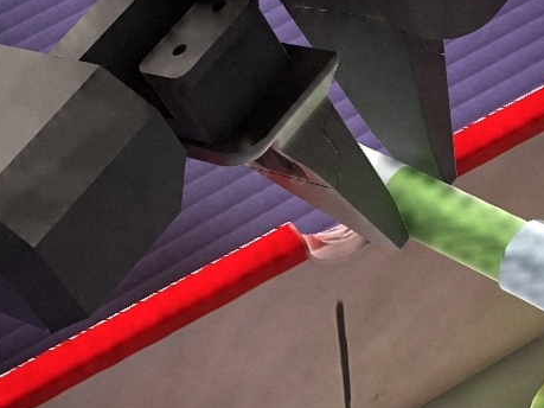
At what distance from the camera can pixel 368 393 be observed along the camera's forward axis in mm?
487

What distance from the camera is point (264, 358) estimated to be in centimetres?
44.5

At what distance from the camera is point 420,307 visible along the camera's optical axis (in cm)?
47.2

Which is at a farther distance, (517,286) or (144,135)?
(517,286)

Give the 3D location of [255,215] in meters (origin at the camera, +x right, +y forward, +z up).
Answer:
(-0.006, 0.568, -0.004)

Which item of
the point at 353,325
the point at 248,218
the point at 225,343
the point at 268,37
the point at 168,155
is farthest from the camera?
the point at 248,218

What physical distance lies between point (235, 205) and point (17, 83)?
0.268 metres

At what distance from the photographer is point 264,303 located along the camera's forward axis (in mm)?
429

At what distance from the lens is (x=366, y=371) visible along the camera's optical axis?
0.479 metres

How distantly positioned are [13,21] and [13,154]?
1.165 feet

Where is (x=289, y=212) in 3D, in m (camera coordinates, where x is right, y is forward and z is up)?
(0.006, 0.567, -0.003)

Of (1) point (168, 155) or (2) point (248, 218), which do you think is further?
(2) point (248, 218)

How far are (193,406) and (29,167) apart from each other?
6.47 inches

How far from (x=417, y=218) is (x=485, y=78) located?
22.8 cm

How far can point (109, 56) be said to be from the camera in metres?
0.320

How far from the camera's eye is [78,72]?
0.982 ft

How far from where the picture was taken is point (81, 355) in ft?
1.329

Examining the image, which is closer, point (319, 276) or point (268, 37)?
point (268, 37)

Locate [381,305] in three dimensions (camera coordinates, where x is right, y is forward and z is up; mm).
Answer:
(30, 460, -27)

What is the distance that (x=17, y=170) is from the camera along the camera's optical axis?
0.289 meters

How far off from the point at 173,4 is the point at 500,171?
14.9 cm

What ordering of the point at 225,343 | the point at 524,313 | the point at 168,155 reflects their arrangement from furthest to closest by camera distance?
1. the point at 524,313
2. the point at 225,343
3. the point at 168,155

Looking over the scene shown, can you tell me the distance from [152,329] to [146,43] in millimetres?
105
